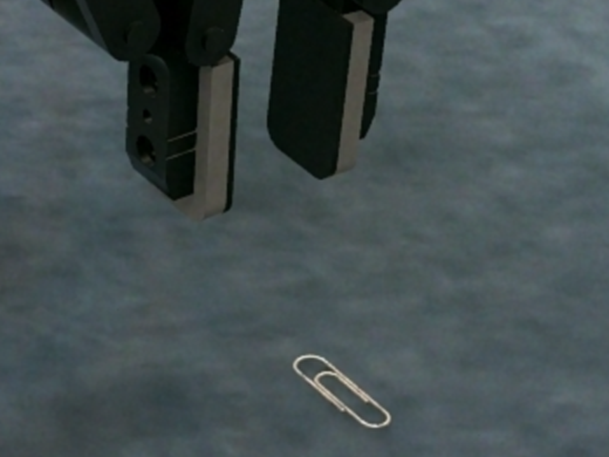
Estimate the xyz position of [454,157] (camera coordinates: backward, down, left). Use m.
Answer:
(-0.717, -0.016, -0.035)

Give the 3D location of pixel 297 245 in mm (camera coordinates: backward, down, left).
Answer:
(-684, 4, 2)

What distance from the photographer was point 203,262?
0.68m

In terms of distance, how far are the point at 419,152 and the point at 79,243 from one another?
0.287 feet

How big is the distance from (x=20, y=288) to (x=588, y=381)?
0.406 ft

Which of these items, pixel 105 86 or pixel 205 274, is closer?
pixel 205 274

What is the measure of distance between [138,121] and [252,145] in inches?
4.50

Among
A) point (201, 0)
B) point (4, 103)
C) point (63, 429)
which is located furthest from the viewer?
point (4, 103)

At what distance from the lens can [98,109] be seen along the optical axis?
2.388 ft

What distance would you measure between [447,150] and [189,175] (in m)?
0.13

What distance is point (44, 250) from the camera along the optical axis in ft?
2.22

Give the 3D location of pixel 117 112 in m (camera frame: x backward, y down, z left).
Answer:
(-0.727, -0.027, 0.044)

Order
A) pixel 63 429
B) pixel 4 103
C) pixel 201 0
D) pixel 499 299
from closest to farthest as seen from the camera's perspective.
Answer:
pixel 201 0 < pixel 63 429 < pixel 499 299 < pixel 4 103

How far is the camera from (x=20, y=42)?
752mm

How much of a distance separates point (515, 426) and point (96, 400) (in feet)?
0.28

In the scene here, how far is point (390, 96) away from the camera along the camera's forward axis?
73.8cm

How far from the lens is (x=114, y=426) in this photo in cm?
62.6

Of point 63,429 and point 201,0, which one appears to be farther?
point 63,429

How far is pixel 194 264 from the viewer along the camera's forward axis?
0.68m

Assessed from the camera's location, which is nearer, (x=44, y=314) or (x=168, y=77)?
(x=168, y=77)

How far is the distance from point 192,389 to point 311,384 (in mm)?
25

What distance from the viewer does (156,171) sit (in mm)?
605

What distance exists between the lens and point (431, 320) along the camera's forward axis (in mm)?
662
